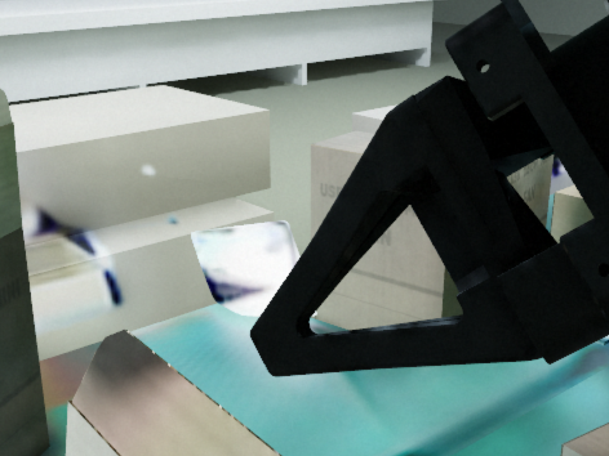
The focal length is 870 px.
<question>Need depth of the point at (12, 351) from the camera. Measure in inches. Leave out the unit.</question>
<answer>30.6</answer>
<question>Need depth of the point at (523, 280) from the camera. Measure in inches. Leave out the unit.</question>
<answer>6.6</answer>
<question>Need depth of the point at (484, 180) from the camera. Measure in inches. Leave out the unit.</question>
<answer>7.8</answer>
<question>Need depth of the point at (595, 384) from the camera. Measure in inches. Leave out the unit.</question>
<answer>38.2</answer>
